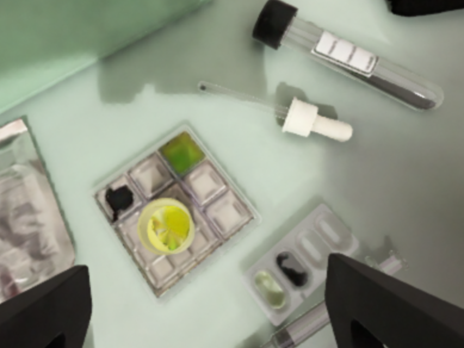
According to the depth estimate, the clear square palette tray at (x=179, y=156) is 8 in from the camera.
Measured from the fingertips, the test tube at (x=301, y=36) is 7 in away.
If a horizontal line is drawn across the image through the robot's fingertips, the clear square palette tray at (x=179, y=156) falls above it.
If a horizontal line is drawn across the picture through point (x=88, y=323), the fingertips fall above it.
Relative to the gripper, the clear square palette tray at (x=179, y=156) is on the left.
